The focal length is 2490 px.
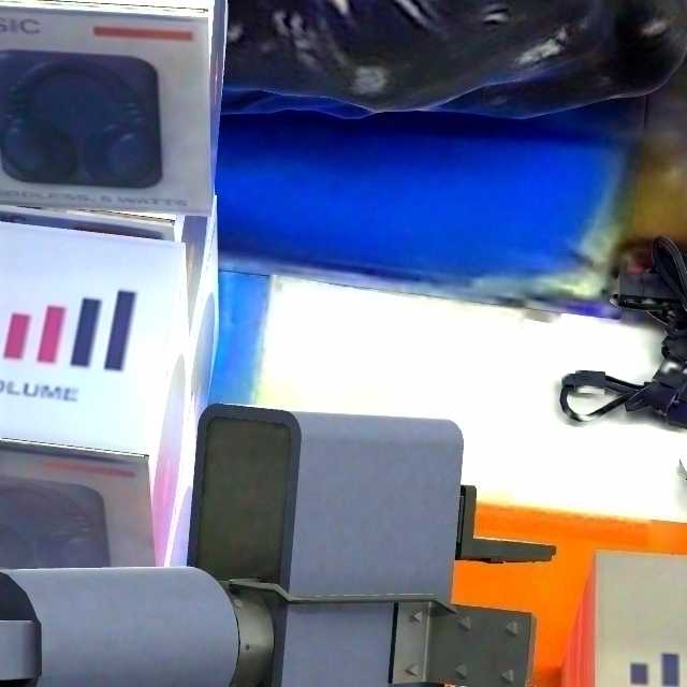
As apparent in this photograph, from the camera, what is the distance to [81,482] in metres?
0.89

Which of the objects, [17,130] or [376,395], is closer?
[17,130]

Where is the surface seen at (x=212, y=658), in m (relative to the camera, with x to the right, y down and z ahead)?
(-0.040, 0.097, 0.763)

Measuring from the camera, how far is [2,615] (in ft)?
2.37

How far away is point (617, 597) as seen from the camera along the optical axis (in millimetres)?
979

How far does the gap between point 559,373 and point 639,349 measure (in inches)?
1.60

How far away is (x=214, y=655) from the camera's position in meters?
0.76

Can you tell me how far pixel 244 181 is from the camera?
121.6 centimetres

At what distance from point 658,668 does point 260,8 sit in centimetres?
34.0

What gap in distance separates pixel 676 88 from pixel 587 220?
0.310 ft

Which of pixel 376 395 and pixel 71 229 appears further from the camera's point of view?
pixel 376 395

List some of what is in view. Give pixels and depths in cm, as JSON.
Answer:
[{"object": "heaped black cable", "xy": [671, 278], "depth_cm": 116.6}]

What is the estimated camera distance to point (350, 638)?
0.81 metres

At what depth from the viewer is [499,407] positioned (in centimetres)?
115.9

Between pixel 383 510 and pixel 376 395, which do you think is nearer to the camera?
pixel 383 510

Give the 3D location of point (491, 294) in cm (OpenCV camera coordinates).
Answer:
(7.1, -2.3, 119.0)

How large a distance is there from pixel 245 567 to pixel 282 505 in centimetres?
2.6

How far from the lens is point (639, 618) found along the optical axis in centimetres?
97.5
